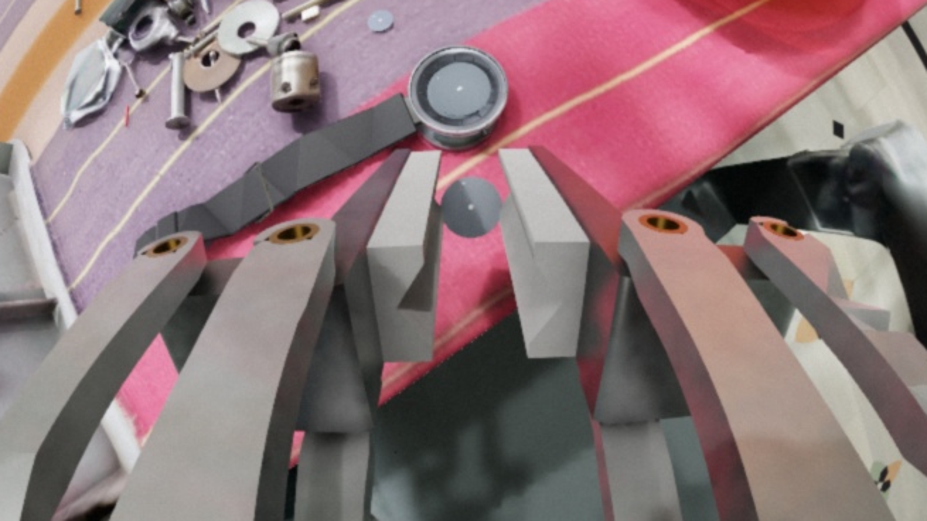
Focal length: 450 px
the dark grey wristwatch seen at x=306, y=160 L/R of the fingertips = Left.
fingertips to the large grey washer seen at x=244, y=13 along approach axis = 8 centimetres.
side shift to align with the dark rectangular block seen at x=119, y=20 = Left by 16 centimetres.
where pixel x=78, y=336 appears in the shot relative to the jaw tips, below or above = Below.
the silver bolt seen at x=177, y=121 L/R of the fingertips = Left.
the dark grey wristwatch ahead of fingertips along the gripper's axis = 4 centimetres.
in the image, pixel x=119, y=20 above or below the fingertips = Above.
